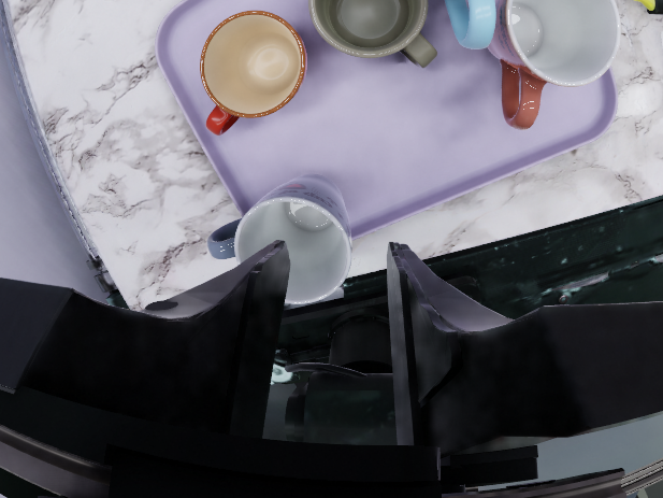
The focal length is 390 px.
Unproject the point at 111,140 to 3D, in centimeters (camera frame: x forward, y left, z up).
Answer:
(29.7, 19.4, 9.3)

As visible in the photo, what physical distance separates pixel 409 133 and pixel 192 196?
18.2 centimetres

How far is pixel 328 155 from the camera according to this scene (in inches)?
11.19

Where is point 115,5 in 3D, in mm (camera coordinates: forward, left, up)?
(243, 180, 195)

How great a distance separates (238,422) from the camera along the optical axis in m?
0.090

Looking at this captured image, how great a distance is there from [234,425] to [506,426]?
2.66 inches

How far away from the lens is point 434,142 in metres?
0.271

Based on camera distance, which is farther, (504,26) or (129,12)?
(129,12)

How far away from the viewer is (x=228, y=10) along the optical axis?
9.48 inches

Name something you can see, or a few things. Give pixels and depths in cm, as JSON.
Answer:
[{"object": "grey-green cup", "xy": [364, 5], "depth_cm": 22.7}, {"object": "red cup", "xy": [235, 79], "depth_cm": 24.5}]

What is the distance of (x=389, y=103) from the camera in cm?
26.2

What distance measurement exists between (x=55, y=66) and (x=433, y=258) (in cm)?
38.3

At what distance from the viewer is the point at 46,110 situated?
288 millimetres

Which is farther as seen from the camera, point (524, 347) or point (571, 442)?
point (571, 442)

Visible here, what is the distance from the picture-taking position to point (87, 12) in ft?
0.806

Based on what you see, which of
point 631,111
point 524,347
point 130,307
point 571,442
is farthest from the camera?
point 571,442

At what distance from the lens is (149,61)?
0.867 feet

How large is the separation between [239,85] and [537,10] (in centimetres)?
21.2
